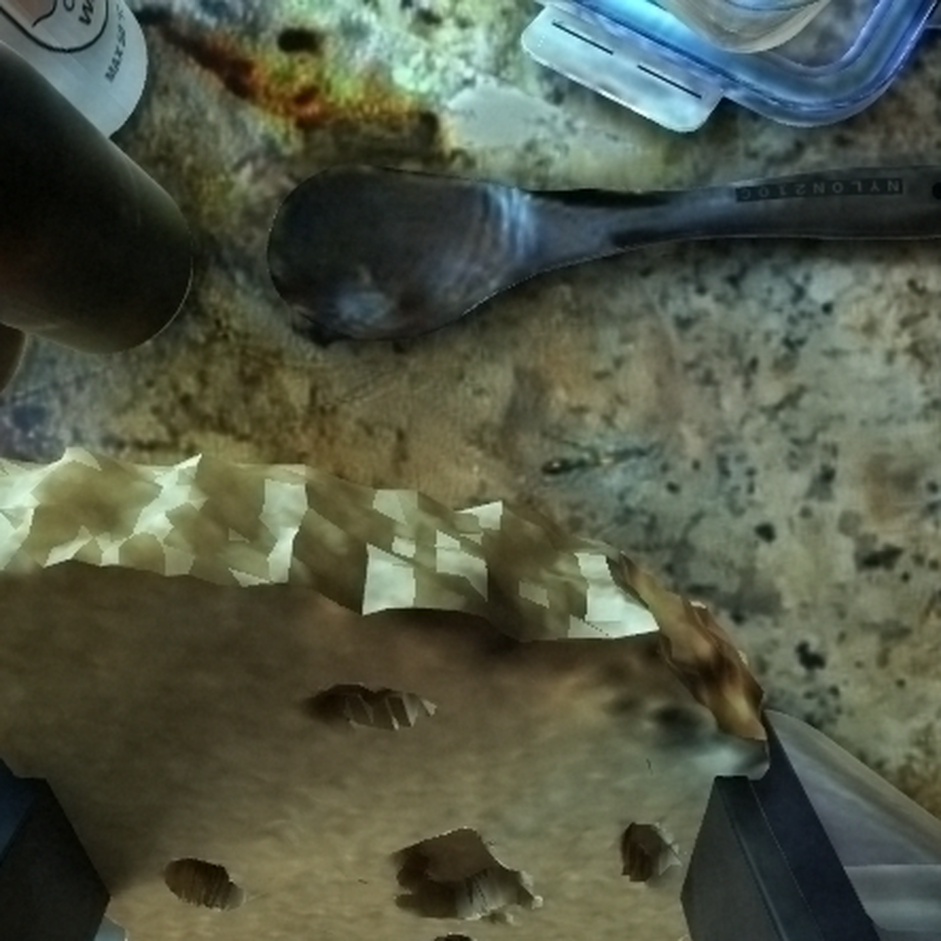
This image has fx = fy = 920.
**Question:** Does the hand's line of travel pass the dark grey utensil at (x=371, y=259) at a distance of 5.1 cm or less? Return a boolean.
**Answer:** True

**Question:** How far must I push the gripper forward so the fingertips line up with the dark grey utensil at (x=371, y=259)? Report lengths in cm. Just the number.
**Answer:** 27.6

